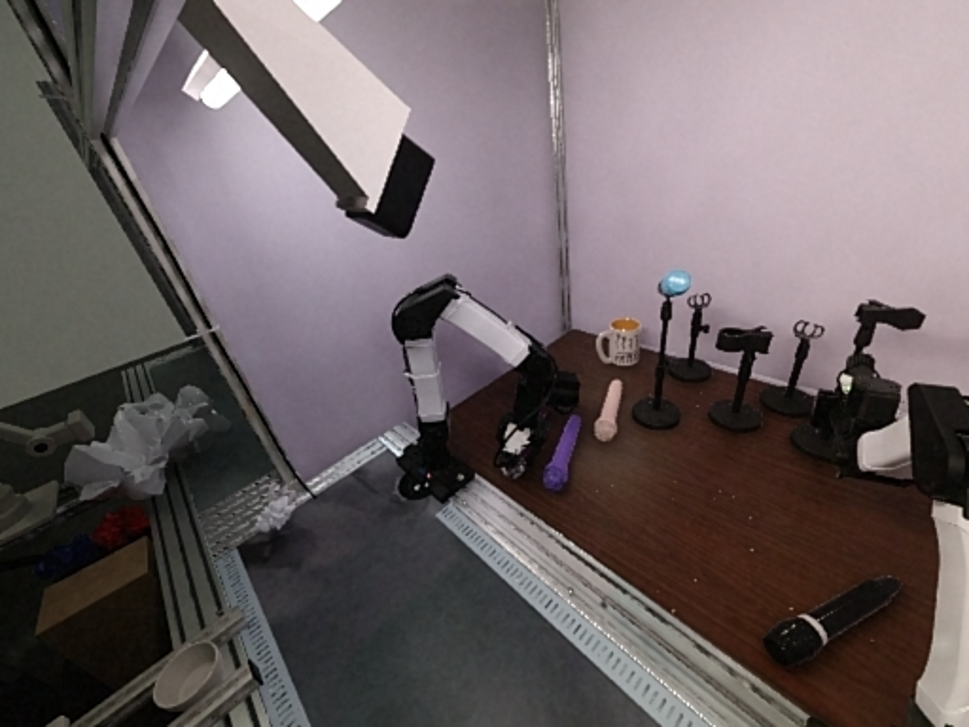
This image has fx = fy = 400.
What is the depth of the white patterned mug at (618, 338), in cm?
122.6
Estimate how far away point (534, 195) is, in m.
1.209
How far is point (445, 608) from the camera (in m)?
0.657
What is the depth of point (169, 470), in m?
1.069
